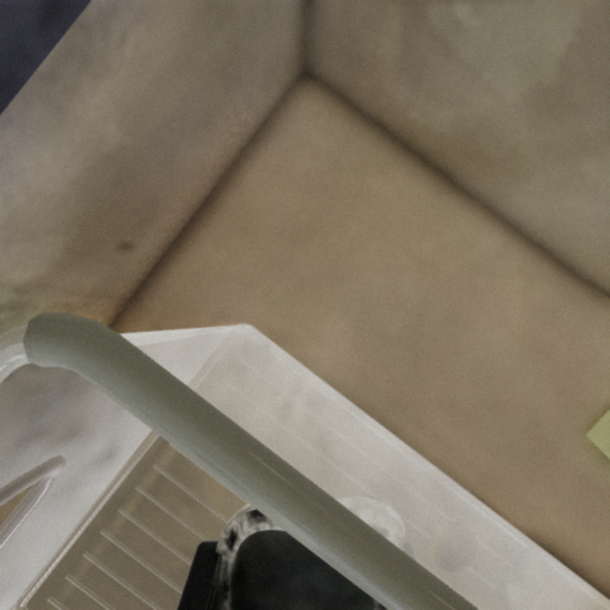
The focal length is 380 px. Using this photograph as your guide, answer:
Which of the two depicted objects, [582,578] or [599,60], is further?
[582,578]

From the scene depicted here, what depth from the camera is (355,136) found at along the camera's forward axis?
0.155 metres

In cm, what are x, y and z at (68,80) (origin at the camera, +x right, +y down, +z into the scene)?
(-4.1, -3.9, 6.6)

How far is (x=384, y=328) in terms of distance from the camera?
15.4 centimetres

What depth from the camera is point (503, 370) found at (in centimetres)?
15.5

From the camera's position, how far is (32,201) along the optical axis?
76mm

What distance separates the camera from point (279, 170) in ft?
0.504

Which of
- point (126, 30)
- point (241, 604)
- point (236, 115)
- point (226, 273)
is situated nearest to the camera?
point (126, 30)

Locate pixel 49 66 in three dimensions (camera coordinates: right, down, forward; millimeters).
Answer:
(-41, -39, 61)

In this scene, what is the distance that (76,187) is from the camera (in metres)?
0.084

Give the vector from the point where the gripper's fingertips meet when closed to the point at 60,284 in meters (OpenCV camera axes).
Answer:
(-0.066, -0.074, 0.001)

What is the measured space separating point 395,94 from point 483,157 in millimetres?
38

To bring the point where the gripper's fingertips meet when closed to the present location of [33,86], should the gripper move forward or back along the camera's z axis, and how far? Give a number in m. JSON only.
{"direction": "back", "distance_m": 0.041}

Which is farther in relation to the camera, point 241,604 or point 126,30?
point 241,604

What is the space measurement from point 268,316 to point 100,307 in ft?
0.198

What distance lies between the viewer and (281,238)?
153 mm

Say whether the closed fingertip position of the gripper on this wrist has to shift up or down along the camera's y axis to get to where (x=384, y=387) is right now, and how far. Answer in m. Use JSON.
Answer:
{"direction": "up", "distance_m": 0.035}

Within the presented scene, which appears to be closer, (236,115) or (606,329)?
(236,115)

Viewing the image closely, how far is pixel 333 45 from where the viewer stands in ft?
0.429

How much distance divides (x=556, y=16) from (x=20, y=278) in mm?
132

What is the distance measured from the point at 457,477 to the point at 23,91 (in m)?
0.175

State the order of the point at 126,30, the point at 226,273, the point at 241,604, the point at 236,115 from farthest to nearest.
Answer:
1. the point at 226,273
2. the point at 236,115
3. the point at 241,604
4. the point at 126,30

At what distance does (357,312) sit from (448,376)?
0.149 ft

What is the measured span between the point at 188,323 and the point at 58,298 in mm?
51

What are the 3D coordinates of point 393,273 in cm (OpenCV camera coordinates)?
(3.6, -1.3, 15.4)

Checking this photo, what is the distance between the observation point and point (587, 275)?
15.3cm

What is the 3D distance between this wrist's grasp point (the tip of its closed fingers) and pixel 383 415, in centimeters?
6.5
